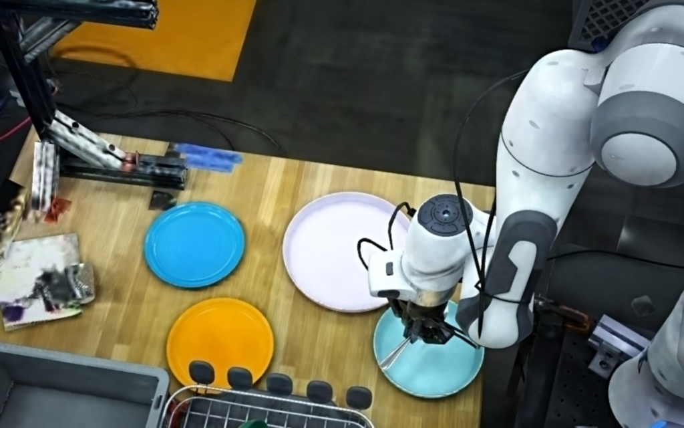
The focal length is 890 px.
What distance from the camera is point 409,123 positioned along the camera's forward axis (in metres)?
2.69

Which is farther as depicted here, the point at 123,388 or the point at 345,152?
the point at 345,152

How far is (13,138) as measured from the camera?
261.3cm

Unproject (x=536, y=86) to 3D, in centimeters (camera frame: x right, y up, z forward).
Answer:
(19.9, 13.0, 90.9)

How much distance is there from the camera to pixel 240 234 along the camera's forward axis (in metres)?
1.60

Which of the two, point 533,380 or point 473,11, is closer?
point 533,380

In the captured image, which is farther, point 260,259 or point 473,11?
point 473,11

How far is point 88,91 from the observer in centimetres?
271.8

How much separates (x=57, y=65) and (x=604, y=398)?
2.04 m

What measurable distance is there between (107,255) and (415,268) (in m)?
0.64

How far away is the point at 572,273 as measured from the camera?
1.54m

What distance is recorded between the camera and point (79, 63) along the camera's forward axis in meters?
2.78

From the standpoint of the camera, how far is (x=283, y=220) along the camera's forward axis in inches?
64.27

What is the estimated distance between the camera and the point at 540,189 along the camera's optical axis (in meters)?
0.98

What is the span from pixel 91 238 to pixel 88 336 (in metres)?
0.20

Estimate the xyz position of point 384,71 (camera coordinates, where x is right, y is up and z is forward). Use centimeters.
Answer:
(13.4, 45.0, 280.1)

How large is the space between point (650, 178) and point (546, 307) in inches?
25.84
